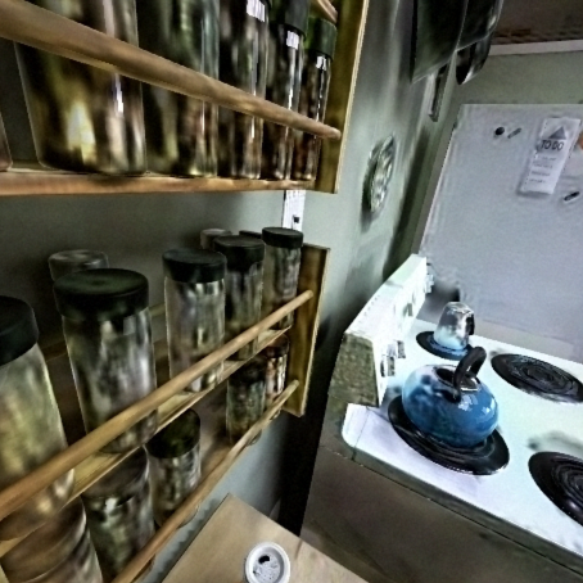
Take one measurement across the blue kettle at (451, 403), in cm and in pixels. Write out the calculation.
Real span ≈ 17.9 cm
Edges: (409, 418), (490, 390)
Span in the image = √((490 - 409)² + (418 - 390)²) = 86 px
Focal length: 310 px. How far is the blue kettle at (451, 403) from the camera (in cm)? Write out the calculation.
Depth = focal length · real span / span in the image = 310 · 17.9 / 86 = 64.5 cm
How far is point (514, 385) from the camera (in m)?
0.884
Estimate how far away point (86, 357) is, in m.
0.155
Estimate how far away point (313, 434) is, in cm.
111.6
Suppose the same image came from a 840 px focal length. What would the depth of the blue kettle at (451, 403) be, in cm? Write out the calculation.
Depth = focal length · real span / span in the image = 840 · 17.9 / 86 = 174.8 cm
